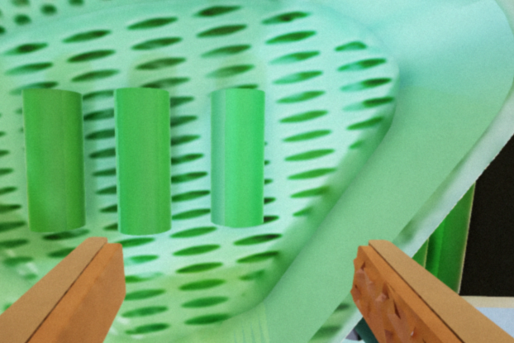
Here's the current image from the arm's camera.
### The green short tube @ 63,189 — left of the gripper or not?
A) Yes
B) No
A

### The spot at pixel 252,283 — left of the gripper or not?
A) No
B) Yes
A

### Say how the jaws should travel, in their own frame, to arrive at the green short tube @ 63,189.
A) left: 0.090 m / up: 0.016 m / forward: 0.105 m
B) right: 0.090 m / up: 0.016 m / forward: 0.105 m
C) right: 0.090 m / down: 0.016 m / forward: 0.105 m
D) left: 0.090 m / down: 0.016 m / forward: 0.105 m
D

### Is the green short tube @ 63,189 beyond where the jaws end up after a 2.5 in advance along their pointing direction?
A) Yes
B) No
A

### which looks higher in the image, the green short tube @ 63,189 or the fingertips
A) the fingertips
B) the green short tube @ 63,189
B

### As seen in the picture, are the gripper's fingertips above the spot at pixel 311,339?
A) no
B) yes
B

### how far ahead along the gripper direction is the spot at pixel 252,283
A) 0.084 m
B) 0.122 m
B

